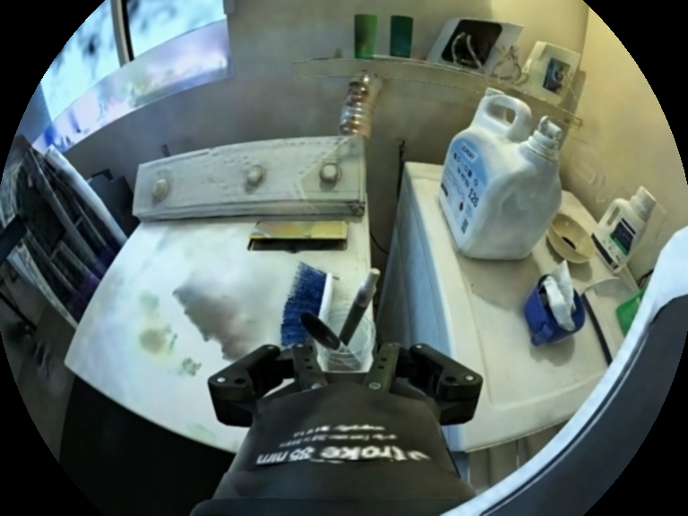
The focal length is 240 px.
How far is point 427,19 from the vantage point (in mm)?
465

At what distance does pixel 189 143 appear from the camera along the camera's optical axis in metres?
0.796

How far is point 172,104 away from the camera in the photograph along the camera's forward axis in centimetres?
65.2

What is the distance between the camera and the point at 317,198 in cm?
54.1

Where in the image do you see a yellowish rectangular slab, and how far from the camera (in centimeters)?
(331, 229), 52.3 centimeters

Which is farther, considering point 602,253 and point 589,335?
point 602,253

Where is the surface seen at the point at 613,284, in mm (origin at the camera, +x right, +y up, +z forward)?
(583, -57, 286)

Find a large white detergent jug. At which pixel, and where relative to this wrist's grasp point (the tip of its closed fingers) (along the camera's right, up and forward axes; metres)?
(515,178), offset (0.226, 0.174, 0.056)

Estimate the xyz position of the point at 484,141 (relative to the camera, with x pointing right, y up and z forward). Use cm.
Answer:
(22.2, 18.4, 30.9)

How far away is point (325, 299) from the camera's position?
0.386 metres

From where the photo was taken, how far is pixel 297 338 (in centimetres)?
35.1

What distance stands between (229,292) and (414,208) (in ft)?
1.406

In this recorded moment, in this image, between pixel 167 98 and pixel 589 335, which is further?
pixel 167 98

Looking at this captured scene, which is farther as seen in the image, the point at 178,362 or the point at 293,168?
the point at 293,168

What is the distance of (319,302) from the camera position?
15.40 inches

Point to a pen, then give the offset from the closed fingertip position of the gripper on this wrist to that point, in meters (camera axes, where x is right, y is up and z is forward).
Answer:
[366,296], offset (0.013, 0.045, -0.050)

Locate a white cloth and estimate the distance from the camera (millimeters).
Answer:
(562, 289), 254 millimeters

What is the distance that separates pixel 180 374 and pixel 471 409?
0.432 metres

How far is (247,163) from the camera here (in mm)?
544

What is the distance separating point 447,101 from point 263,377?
939 mm

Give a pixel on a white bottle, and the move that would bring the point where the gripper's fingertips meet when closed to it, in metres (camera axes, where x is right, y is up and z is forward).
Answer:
(614, 234), offset (0.664, 0.127, 0.123)

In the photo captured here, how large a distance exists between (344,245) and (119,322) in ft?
1.855

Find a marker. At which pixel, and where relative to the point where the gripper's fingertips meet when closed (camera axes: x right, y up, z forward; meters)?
[327,338], offset (-0.011, 0.019, -0.054)
